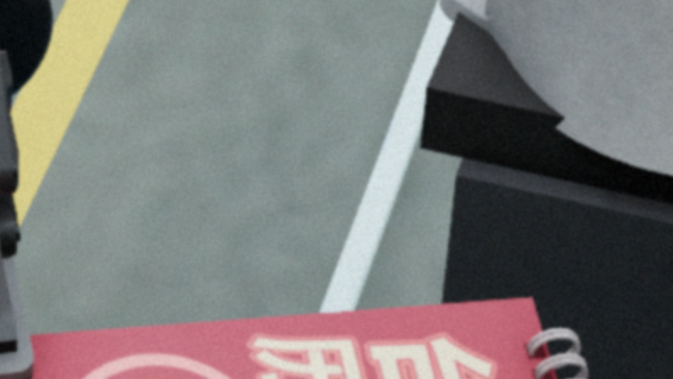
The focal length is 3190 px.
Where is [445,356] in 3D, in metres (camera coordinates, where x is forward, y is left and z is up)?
(0.837, -0.029, -0.044)

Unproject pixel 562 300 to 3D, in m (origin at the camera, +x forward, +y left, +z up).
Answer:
(1.111, -0.078, -0.038)

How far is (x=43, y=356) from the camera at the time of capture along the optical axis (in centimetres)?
82.3

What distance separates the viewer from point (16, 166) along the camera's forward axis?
826mm

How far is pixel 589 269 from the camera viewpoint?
110.0 cm

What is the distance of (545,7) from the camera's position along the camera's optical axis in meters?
1.074

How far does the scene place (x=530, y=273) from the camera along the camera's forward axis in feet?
3.634

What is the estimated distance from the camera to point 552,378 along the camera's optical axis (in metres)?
0.834

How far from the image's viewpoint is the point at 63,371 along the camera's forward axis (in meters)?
0.820

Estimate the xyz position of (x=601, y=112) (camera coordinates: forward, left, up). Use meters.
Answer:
(1.065, -0.088, 0.026)

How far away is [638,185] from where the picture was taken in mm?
1084

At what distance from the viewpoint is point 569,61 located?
1.069m
